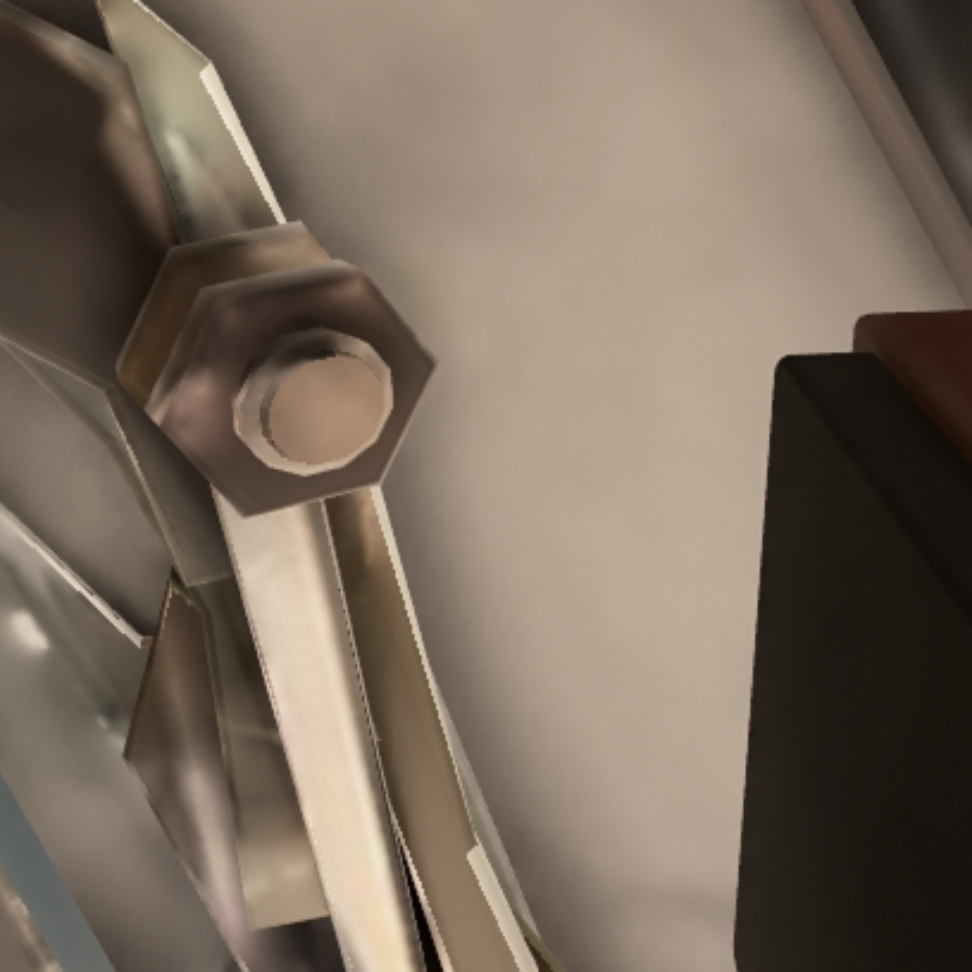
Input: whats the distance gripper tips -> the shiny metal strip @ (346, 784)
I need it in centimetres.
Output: approx 6.6 cm
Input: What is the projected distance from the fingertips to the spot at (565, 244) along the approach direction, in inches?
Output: Something like 2.8 in.
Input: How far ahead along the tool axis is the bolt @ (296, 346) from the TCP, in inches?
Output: Around 1.5 in forward.
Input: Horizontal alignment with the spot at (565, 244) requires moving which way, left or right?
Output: I'd say right.
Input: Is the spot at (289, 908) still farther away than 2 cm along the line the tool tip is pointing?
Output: yes
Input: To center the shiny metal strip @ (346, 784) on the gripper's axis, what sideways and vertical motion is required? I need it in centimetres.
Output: You'd move 0.3 cm right and 4.0 cm down.
